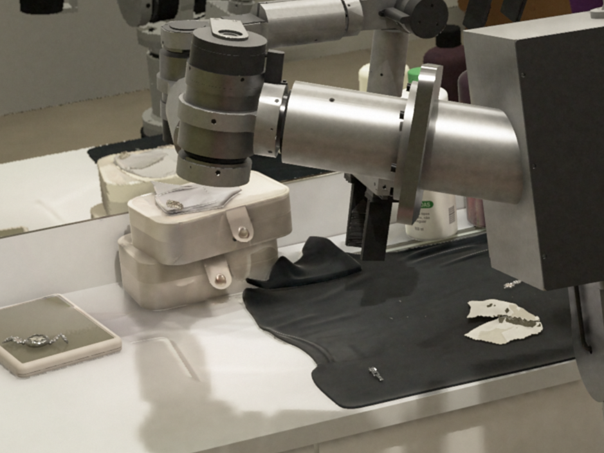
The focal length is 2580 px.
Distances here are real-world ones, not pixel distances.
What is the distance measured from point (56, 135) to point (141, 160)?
0.118m

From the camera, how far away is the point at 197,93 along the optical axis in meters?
2.516

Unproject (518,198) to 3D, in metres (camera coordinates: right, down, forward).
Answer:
(0.210, -0.027, 2.500)

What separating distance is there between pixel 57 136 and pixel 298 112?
2.400 ft

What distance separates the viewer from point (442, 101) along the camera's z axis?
251.7 cm

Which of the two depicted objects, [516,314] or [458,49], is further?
[458,49]

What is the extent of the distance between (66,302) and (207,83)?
2.384 feet

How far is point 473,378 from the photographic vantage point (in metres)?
2.885

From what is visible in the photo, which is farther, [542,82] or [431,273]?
[431,273]

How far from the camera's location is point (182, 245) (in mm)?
3115

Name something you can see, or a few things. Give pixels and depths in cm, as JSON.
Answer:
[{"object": "white case", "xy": [245, 219], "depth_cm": 313.4}, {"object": "cream polishing cloth", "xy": [505, 326], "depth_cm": 300.3}, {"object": "silver watch", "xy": [31, 340], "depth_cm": 303.6}]

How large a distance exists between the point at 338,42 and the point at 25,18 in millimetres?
411

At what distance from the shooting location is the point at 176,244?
10.213 ft

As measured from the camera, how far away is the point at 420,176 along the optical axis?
8.160ft

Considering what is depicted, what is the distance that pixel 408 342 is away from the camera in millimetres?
2998

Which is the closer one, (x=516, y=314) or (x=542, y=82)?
(x=542, y=82)

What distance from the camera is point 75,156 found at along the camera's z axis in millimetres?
3188

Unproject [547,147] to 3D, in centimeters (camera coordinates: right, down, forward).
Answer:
(23.3, -7.5, 245.6)
